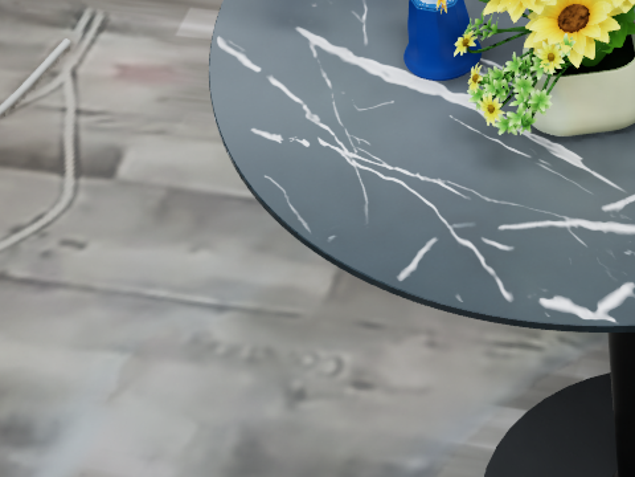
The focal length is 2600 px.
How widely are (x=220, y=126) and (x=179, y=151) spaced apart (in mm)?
1068

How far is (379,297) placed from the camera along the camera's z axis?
129.01 inches

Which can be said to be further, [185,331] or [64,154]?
[64,154]

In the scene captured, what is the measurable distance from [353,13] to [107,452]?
812 mm

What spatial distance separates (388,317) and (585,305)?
1.03 metres

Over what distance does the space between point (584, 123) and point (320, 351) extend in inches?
36.28

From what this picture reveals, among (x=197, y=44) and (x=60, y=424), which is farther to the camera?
(x=197, y=44)

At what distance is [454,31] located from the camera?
2.44 meters

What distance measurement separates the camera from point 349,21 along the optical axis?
2550 mm

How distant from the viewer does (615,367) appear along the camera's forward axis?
110.37 inches

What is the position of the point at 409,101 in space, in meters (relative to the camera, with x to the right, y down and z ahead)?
(0.087, -0.129, 2.453)

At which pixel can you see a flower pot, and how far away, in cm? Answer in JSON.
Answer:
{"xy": [572, 90], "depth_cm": 233.9}

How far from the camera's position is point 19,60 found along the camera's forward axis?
146.14 inches

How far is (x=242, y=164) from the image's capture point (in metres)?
2.42

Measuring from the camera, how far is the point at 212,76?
251.7 centimetres

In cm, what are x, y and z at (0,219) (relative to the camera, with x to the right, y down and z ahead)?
(-42.3, -2.6, 347.4)

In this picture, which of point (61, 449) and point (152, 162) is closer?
point (61, 449)

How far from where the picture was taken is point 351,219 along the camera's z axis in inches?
92.40
